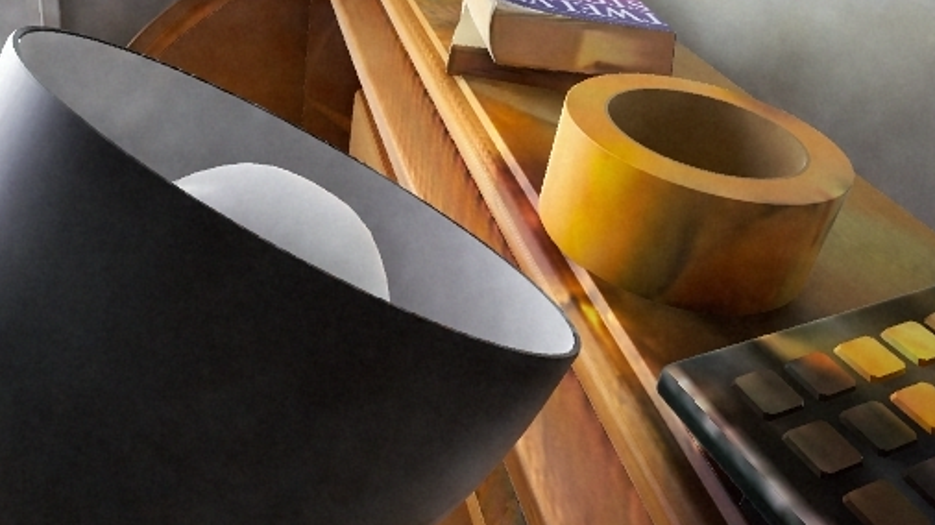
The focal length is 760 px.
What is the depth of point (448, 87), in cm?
43.7
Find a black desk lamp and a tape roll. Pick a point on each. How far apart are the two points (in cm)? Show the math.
Black desk lamp: at (300, 317), depth: about 10.1 cm
Tape roll: at (684, 180), depth: about 25.7 cm
Gap across the image: about 10.7 cm
Depth gap = 25.7 - 10.1 = 15.6 cm
Straight-line distance = sqrt(gap across the image^2 + depth gap^2) = sqrt(10.7^2 + 15.6^2) = 18.9 cm
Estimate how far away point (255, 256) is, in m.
0.099
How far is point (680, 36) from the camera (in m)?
0.666
